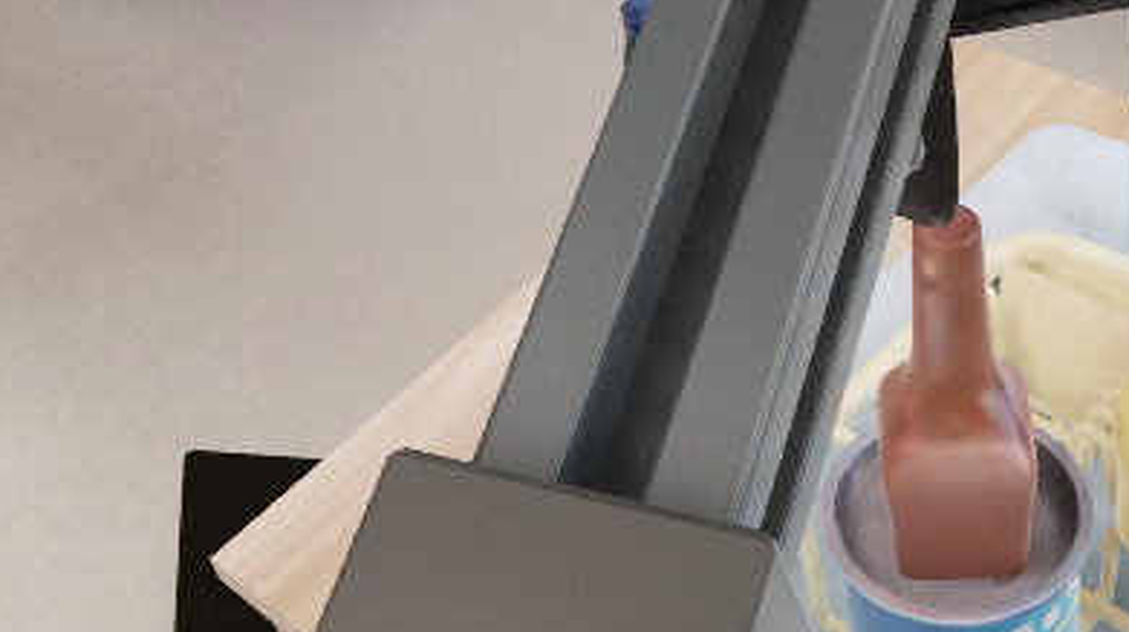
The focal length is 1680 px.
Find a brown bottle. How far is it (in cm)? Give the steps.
Position in the image: (936, 414)
Edges: (877, 392), (1027, 392)
Apparent size = 1027 − 877 = 150 px
Physical size ≈ 3.4 cm
Depth = focal length × physical size ÷ apparent size = 1680 × 3.4 ÷ 150 = 38.1 cm
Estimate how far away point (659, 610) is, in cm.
10.4
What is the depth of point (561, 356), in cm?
12.1
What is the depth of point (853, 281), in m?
0.13
